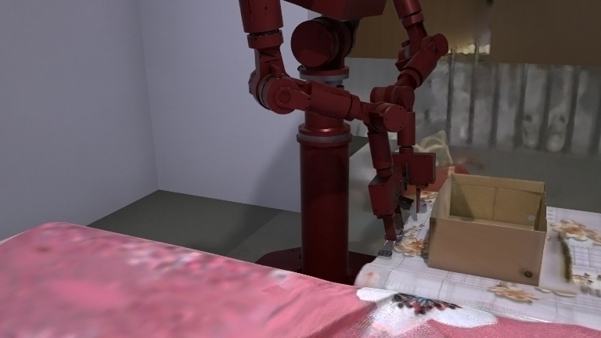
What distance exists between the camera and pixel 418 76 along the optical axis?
1412 mm

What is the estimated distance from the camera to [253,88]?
3.305ft

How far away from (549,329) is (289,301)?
1.444 ft

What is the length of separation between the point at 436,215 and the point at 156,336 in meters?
0.67

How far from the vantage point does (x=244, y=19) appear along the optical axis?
0.95 m

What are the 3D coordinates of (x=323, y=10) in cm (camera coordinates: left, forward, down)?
(-4.9, 114.3, -33.7)

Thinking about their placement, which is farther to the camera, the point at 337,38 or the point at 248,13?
the point at 337,38

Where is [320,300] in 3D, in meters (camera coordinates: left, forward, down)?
(-0.036, 0.979, 0.240)

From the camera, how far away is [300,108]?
0.97m

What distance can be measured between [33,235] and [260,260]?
27.48 inches

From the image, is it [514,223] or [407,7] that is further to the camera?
[407,7]

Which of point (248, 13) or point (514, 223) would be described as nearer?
point (248, 13)

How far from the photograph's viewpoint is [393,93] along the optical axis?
1.35 meters

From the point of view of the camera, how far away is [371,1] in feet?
4.12

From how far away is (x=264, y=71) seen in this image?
99.0 cm

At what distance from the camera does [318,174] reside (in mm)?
1355

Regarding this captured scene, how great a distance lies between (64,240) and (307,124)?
636 millimetres

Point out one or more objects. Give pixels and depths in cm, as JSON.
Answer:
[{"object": "brown cardboard box", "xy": [488, 244], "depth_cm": 109.8}]
